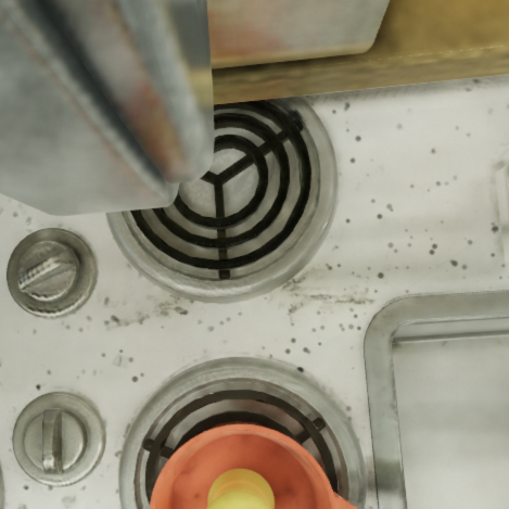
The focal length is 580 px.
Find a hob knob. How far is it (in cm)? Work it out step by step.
Pixel: (48, 267)
Edges: (20, 257), (76, 285)
Size in pixels = √((76 - 20)² + (285 - 257)²) = 63 px
Real size ≈ 3.6 cm
Distance from the camera = focal length × real size / size in pixels = 580 × 3.6 / 63 = 33.1 cm
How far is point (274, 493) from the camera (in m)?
0.301
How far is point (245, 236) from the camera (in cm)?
31.5
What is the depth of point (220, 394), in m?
0.309
